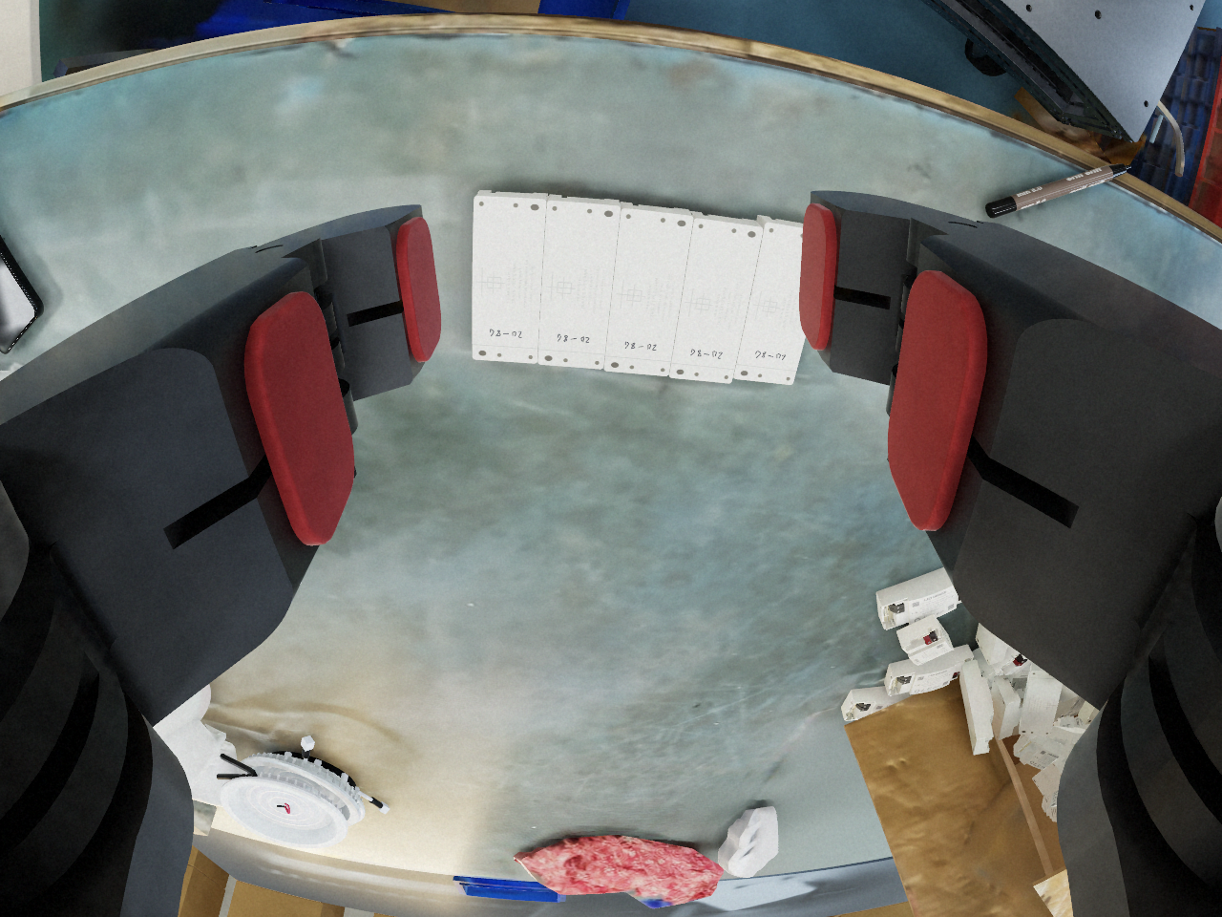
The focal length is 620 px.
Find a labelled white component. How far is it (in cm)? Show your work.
Pixel: (716, 278)
Edge pixels: (681, 294), (748, 302)
Span in pixels = sqrt((748 - 681)^2 + (302 - 294)^2) = 67 px
Real span: about 3.6 cm
Distance from the camera = focal length * real span / span in pixels = 620 * 3.6 / 67 = 33.3 cm
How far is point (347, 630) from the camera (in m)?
0.51
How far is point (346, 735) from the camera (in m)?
0.62
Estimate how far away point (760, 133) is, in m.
0.28
